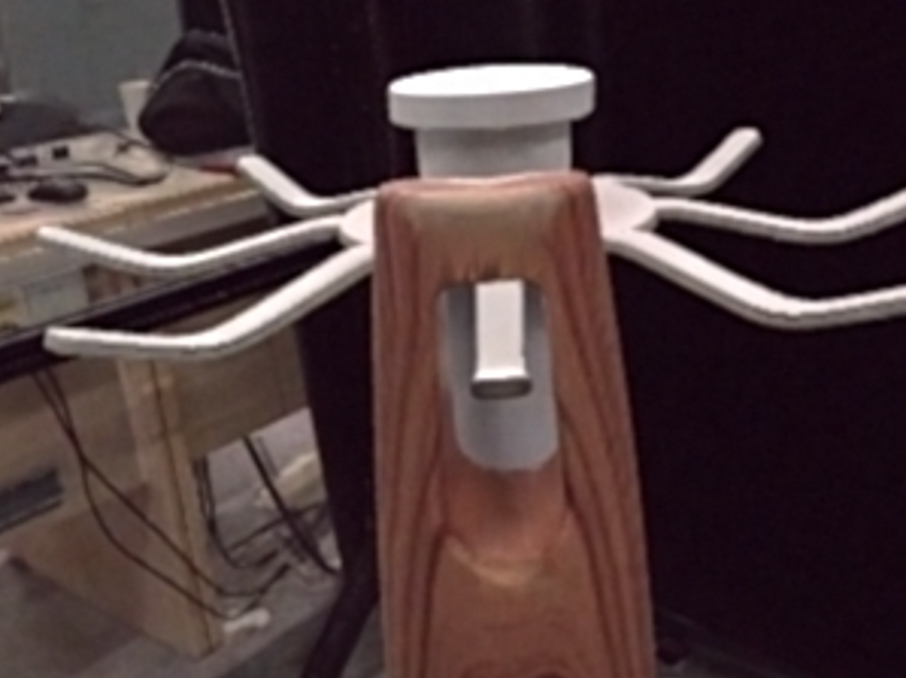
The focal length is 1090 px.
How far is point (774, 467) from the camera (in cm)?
144.3
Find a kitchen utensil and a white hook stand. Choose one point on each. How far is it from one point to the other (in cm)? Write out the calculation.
Kitchen utensil: at (474, 646), depth ~ 8.5 cm
White hook stand: at (631, 234), depth ~ 12.6 cm
Offset across the image ~ 4.1 cm
Depth offset = 12.6 - 8.5 = 4.1 cm
Distance = sqrt(offset across the image**2 + depth offset**2) = sqrt(4.1**2 + 4.1**2) = 5.8 cm
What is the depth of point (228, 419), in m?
1.744
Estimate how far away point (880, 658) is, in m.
1.439
